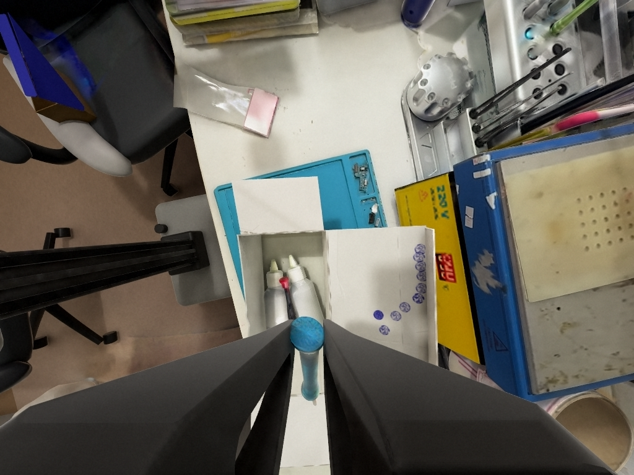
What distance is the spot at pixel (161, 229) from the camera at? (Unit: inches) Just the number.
34.3
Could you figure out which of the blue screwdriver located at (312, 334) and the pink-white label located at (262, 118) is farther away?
pink-white label
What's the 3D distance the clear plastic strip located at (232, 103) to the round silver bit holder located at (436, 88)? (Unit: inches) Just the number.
10.7
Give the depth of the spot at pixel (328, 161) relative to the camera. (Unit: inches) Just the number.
12.0
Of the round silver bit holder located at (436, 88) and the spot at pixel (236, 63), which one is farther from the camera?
spot at pixel (236, 63)
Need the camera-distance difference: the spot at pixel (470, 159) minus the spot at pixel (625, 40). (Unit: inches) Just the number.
-2.2
